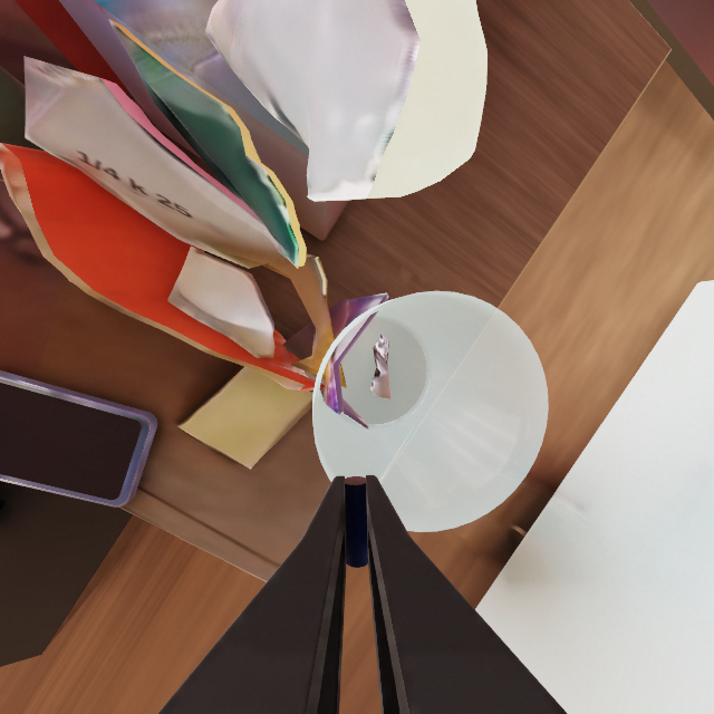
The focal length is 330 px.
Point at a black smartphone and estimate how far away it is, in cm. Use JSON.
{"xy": [52, 437], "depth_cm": 25.4}
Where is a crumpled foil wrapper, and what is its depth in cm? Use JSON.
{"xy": [380, 385], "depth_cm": 28.6}
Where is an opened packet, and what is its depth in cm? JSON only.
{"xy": [163, 224], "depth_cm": 20.0}
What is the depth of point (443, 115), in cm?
10.3
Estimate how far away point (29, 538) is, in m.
0.72
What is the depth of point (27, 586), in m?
0.72
